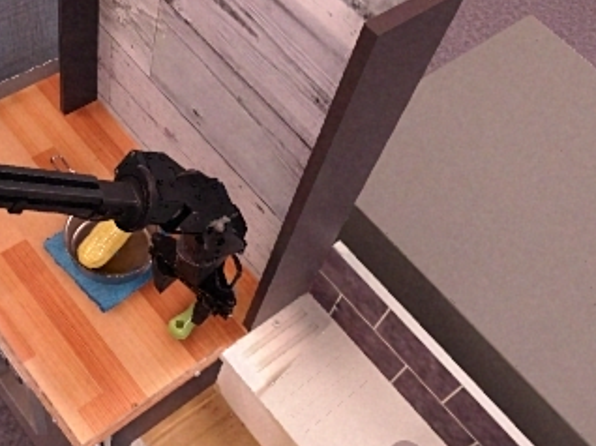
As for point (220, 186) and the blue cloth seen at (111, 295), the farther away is the blue cloth seen at (111, 295).
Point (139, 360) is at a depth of 73.3cm.
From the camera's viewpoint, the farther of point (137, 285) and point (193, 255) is point (137, 285).
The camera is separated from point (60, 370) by 70.8cm.
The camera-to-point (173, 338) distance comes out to 75.4cm.
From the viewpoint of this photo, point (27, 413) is 96.4cm away.
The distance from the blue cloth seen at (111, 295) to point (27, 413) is 32.1cm.
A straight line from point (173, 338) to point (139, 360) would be 4.2cm long.
